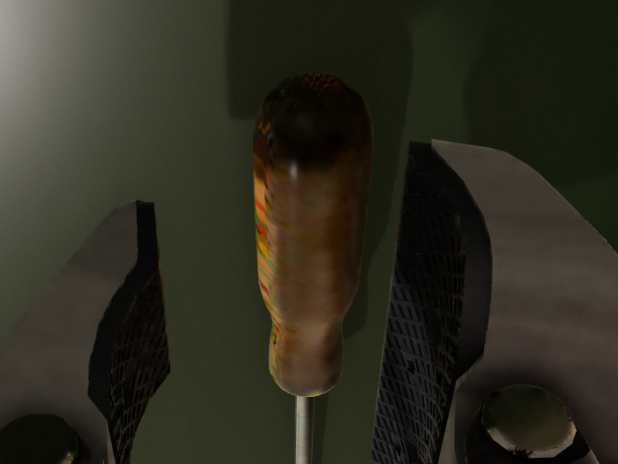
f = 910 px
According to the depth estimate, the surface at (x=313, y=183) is 129 mm from the camera.
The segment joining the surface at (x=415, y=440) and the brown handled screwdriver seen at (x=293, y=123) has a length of 45 mm.
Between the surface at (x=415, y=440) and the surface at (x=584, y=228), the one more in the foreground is the surface at (x=584, y=228).
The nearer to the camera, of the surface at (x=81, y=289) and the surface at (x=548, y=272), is the surface at (x=548, y=272).
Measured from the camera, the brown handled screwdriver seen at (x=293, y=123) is 125 mm away.
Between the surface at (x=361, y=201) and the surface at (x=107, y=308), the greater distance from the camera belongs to the surface at (x=361, y=201).
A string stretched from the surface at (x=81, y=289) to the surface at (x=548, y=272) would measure 54 mm.
